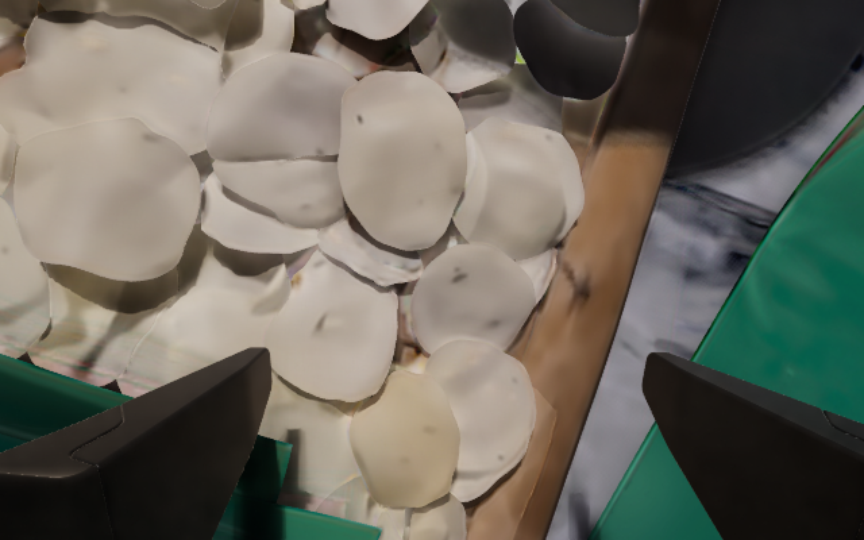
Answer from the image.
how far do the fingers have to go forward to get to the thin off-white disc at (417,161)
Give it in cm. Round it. 5 centimeters.
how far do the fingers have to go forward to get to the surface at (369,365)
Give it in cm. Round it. 4 centimeters.
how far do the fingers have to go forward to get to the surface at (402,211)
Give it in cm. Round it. 5 centimeters.
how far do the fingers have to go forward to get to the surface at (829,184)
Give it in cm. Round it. 9 centimeters.
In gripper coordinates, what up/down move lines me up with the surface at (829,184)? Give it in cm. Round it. Up 3 centimeters.
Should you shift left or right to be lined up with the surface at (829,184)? Right.
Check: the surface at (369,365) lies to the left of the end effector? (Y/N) Y.
